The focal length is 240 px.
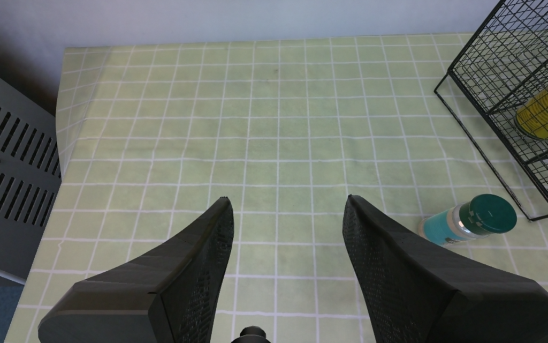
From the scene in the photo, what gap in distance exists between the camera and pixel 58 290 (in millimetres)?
300

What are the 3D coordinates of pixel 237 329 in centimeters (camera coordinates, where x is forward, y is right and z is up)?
(27.5, -4.1, -17.8)

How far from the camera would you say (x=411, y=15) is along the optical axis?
42.8 cm

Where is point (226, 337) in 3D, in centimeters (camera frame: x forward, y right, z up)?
(27.2, -5.3, -18.6)

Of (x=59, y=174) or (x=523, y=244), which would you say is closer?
(x=523, y=244)

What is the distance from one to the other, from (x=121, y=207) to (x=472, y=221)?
411 millimetres

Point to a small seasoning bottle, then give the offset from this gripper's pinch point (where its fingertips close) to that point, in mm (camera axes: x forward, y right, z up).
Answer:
(437,228), offset (153, 176, -43)

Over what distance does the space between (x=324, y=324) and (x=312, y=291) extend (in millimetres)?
35

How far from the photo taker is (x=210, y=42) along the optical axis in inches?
18.69

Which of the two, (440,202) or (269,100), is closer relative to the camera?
(440,202)

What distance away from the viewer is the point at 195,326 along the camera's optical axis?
0.070 m

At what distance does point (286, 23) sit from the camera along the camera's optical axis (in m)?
0.441

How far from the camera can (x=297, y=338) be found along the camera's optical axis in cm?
26.9

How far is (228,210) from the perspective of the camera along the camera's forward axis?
10.9 cm

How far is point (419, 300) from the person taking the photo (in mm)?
57

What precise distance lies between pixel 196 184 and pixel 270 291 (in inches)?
6.85

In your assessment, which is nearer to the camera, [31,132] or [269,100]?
[269,100]

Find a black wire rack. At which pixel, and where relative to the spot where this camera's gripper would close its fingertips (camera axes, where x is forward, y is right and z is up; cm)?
(461, 86), offset (22.7, 26.0, 14.2)

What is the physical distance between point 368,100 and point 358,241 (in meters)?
0.355
